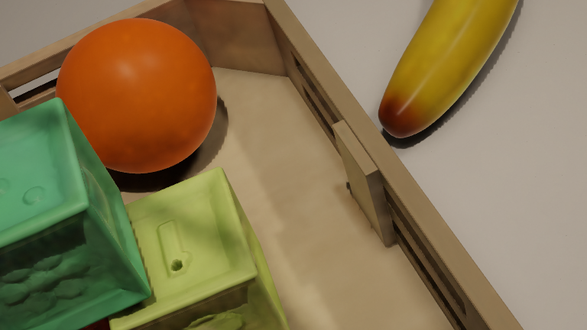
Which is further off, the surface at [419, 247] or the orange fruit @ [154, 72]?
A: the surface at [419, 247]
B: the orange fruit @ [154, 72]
B
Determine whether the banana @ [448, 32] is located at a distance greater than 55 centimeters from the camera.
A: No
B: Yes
A
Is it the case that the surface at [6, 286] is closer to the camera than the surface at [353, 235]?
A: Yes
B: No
A
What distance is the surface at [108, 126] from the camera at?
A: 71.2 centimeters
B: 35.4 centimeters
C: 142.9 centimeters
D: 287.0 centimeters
B
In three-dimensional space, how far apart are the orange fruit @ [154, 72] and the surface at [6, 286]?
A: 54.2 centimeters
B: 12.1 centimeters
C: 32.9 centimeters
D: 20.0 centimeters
B
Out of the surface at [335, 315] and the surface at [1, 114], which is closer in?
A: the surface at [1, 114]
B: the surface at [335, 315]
B
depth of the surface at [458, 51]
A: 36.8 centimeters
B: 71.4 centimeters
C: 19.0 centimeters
A
